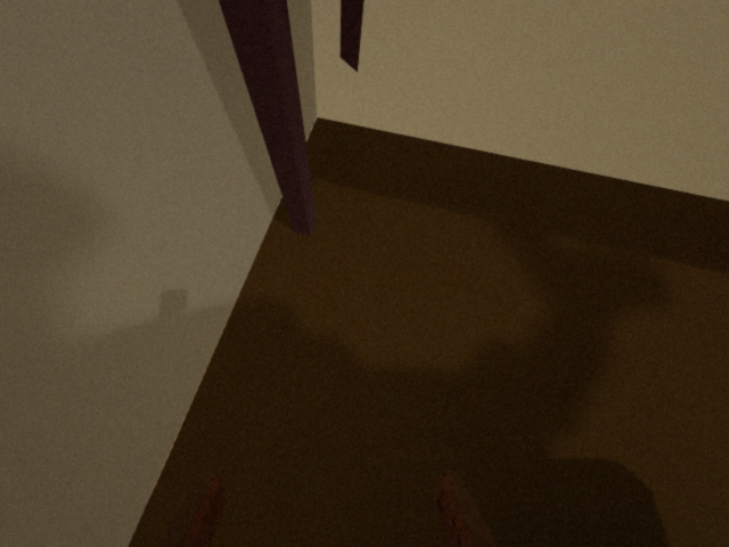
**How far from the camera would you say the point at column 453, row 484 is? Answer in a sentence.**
Seen from the camera, the point at column 453, row 484 lies at a depth of 85 mm.

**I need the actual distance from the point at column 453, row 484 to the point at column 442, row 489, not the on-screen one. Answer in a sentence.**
The point at column 453, row 484 and the point at column 442, row 489 are 4 mm apart.

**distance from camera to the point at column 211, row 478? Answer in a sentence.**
The camera is separated from the point at column 211, row 478 by 77 mm.

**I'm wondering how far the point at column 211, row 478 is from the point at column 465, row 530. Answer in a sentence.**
In the real scene, the point at column 465, row 530 and the point at column 211, row 478 are separated by 79 mm, point to point.

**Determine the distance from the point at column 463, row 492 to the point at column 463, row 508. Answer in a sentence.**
Measured point to point, the point at column 463, row 492 and the point at column 463, row 508 are 5 mm apart.

